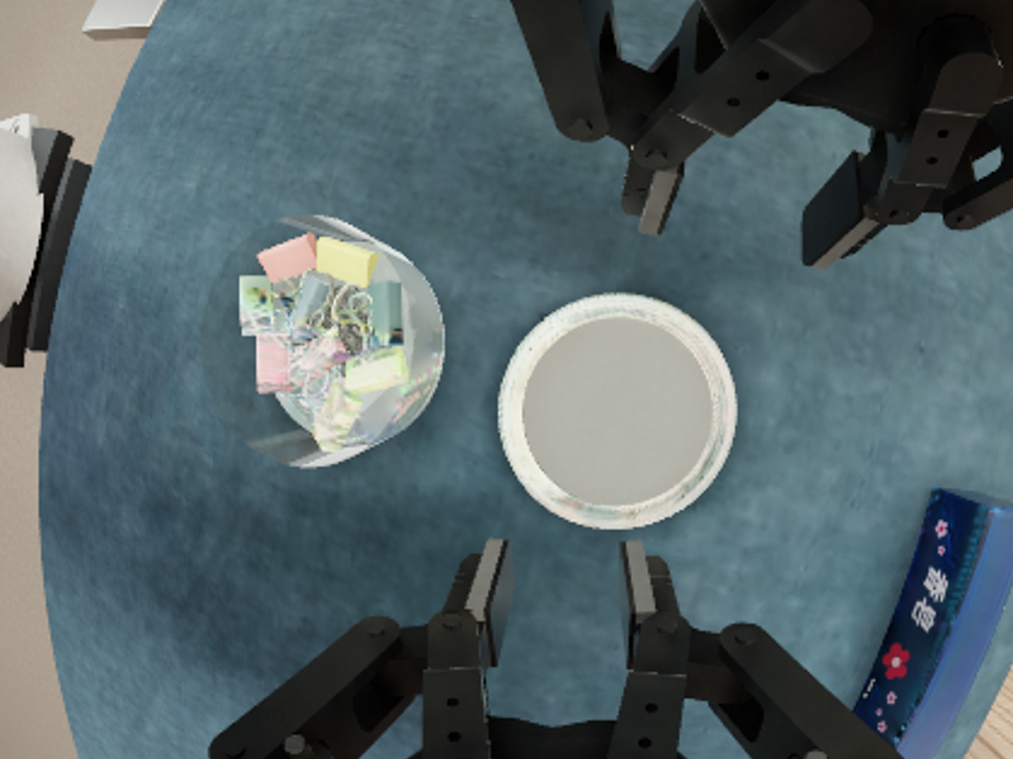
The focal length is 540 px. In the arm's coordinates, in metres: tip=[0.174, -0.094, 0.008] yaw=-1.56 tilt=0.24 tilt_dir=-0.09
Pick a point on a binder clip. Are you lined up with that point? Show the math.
Binder clip: pixel (313, 358)
Spot straight below the gripper: (567, 504)
Offset right in the picture ≈ -0.103 m
Offset up in the picture ≈ 0.064 m
Picture right, in the arm's axes = (cos(yaw), sin(yaw)) = (cos(-1.56), sin(-1.56)) = (0.011, -1.000)
Picture up, in the arm's axes = (-sin(yaw), cos(yaw)) = (1.000, 0.011)
Move = offset right × picture right + offset up × picture up = -0.103 × (0.011, -1.000) + 0.064 × (1.000, 0.011) = (0.063, 0.104) m
Goal = tip + move = (0.174, -0.094) + (0.063, 0.104) = (0.237, 0.010) m
Length of the move = √(0.063² + 0.104²) = 0.122 m
Lined up (within 0.02 m)? 0.122 ≥ 0.02, so no
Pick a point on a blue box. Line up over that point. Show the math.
Blue box: pixel (965, 535)
Spot straight below the gripper: (567, 504)
Offset right in the picture ≈ 0.194 m
Offset up in the picture ≈ -0.024 m
Picture right, in the arm's axes = (cos(yaw), sin(yaw)) = (cos(-1.56), sin(-1.56)) = (0.011, -1.000)
Picture up, in the arm's axes = (-sin(yaw), cos(yaw)) = (1.000, 0.011)
Move = offset right × picture right + offset up × picture up = 0.194 × (0.011, -1.000) + (-0.024) × (1.000, 0.011) = (-0.022, -0.194) m
Goal = tip + move = (0.174, -0.094) + (-0.022, -0.194) = (0.152, -0.288) m
Length of the move = √((-0.022)² + (-0.194)²) = 0.195 m
Lined up to begin with (within 0.02 m)? 0.195 ≥ 0.02, so no
